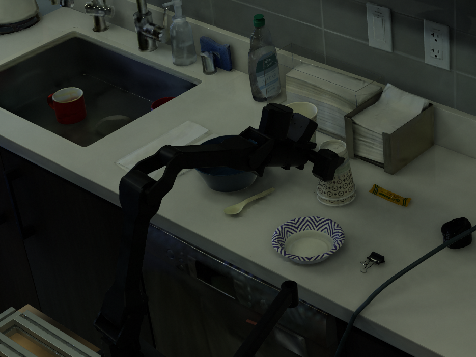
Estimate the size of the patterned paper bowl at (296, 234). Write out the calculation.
Actual size ≈ 15.2 cm
Opposite edges: (271, 240), (344, 240)
Size in pixels = 344 − 271 = 73 px
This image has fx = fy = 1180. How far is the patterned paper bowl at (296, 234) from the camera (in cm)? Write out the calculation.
Depth = focal length × actual size ÷ size in pixels = 1180 × 15.2 ÷ 73 = 245.7 cm
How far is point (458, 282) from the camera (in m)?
2.37
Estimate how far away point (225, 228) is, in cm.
257.9
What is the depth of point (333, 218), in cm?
258.3
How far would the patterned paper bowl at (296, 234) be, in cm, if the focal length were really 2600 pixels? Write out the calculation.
Depth = focal length × actual size ÷ size in pixels = 2600 × 15.2 ÷ 73 = 541.4 cm
